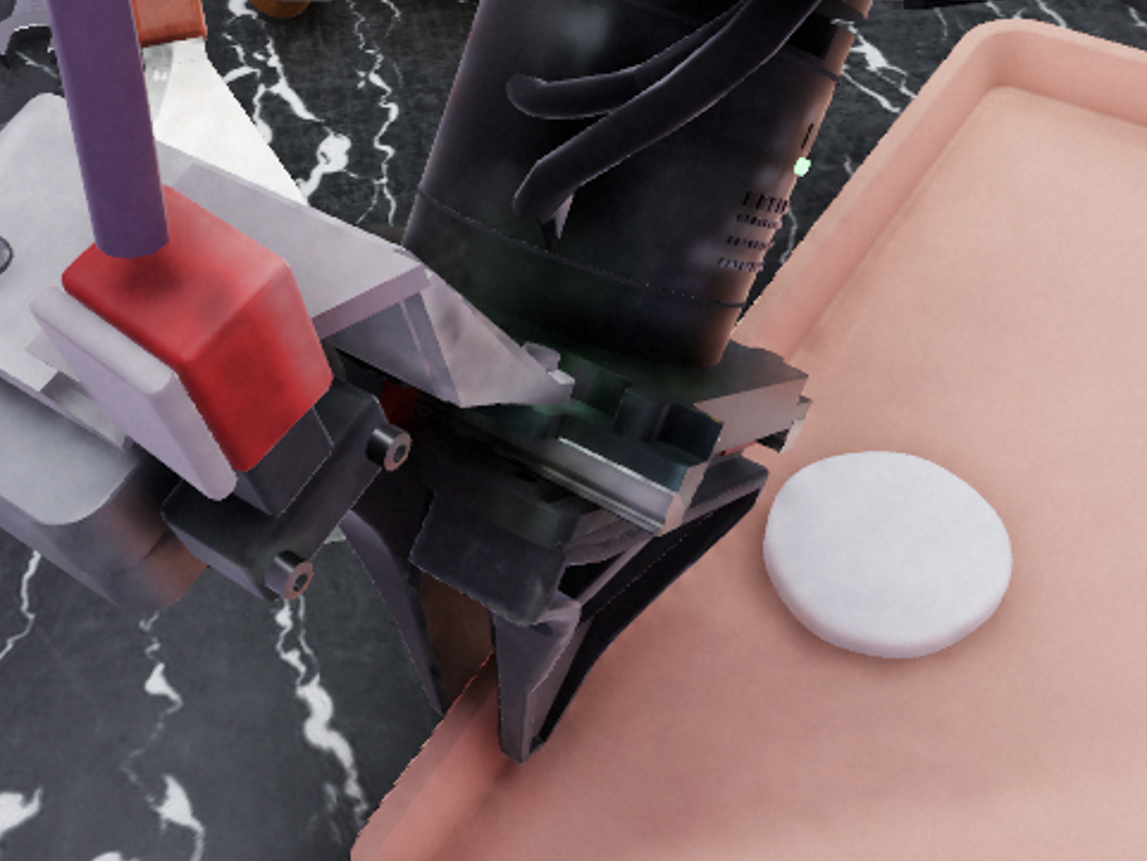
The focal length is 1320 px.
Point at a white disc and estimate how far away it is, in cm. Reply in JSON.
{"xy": [847, 516], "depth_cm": 31.2}
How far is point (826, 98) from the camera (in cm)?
19.9
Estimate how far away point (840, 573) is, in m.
0.303
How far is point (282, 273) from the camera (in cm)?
11.4
